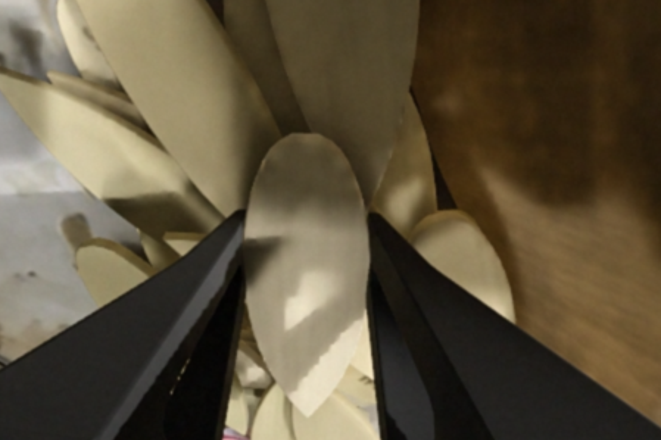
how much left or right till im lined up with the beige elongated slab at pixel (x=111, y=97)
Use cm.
5.6 centimeters to the left

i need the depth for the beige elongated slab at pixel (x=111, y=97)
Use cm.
About 12.2 centimeters

